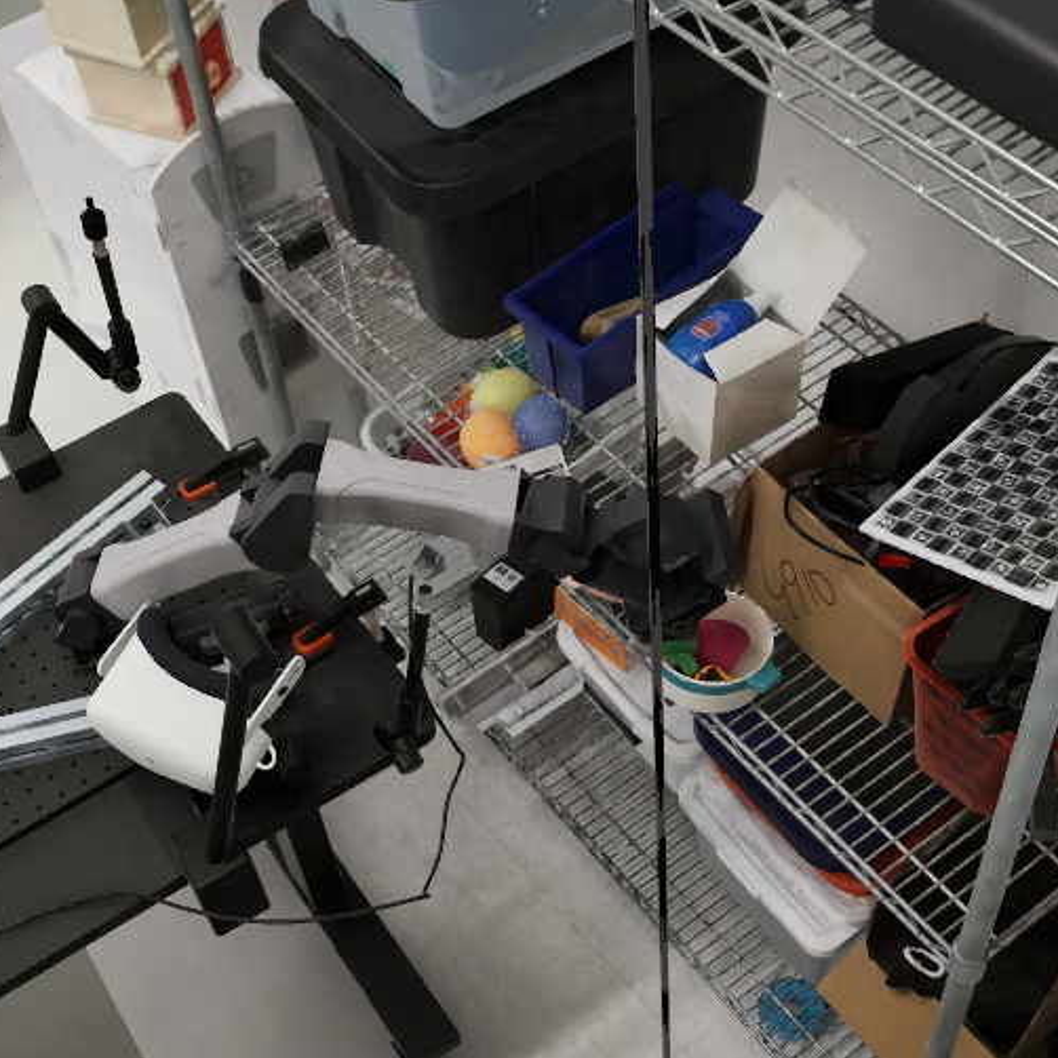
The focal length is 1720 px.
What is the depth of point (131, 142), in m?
2.306
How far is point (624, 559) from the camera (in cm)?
156.0
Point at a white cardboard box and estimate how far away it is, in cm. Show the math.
Location: (801, 228)
Edge pixels: (662, 423), (860, 231)
Size in the image = √((860 − 662)² + (423 − 231)²) = 276 px
True size ≈ 31.1 cm
Distance from the camera = focal length × true size ÷ size in the image = 1720 × 31.1 ÷ 276 = 193.8 cm
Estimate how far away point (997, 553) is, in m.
1.469
